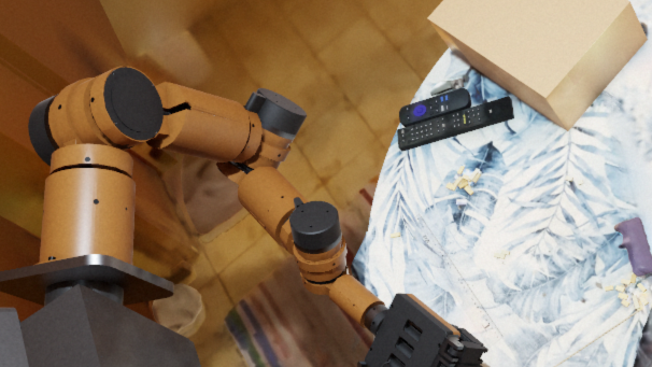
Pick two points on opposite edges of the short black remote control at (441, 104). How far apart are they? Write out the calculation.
True size ≈ 14.1 cm
Edge pixels: (399, 118), (469, 96)
Size in the image = √((469 - 399)² + (118 - 96)²) = 73 px
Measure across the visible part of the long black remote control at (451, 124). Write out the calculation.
True size ≈ 22.5 cm
Edge pixels: (398, 140), (513, 106)
Size in the image = √((513 - 398)² + (140 - 106)²) = 120 px
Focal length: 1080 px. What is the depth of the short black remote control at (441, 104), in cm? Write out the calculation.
Distance = focal length · true size / size in the image = 1080 · 14.1 / 73 = 208.6 cm
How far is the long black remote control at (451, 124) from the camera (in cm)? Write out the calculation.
Distance = focal length · true size / size in the image = 1080 · 22.5 / 120 = 202.5 cm
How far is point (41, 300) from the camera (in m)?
1.624
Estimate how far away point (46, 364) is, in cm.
139.6
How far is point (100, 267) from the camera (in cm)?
149.3
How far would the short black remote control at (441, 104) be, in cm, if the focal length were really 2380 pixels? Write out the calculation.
Distance = focal length · true size / size in the image = 2380 · 14.1 / 73 = 459.7 cm
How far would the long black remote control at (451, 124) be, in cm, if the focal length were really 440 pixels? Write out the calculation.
Distance = focal length · true size / size in the image = 440 · 22.5 / 120 = 82.5 cm
